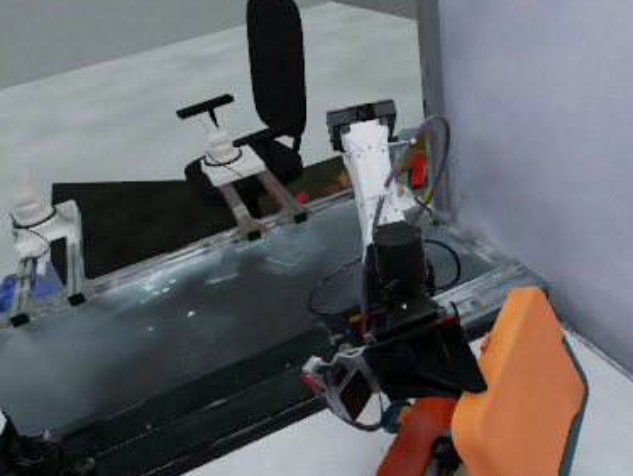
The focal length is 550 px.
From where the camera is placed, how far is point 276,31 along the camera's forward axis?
7.060ft

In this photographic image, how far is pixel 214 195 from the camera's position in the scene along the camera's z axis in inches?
85.52

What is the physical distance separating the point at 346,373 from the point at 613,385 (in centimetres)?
45.1

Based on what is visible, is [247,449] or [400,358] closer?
[400,358]

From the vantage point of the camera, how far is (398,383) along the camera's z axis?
568mm

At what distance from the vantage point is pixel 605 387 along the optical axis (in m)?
0.797

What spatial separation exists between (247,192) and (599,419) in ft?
5.330

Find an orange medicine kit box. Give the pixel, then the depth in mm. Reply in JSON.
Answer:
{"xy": [550, 393], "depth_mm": 556}

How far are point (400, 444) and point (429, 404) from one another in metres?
0.087

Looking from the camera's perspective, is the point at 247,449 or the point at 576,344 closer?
the point at 247,449

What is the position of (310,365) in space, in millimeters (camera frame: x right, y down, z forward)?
(-6, 139, 607)

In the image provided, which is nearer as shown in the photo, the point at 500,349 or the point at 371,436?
the point at 500,349

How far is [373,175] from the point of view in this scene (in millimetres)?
729

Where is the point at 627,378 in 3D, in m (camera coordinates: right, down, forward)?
(0.449, 0.203, 0.803)

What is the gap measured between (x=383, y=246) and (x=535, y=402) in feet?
0.704

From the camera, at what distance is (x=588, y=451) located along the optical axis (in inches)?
28.40

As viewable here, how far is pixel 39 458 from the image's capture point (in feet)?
2.804

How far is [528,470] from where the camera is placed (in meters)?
0.497
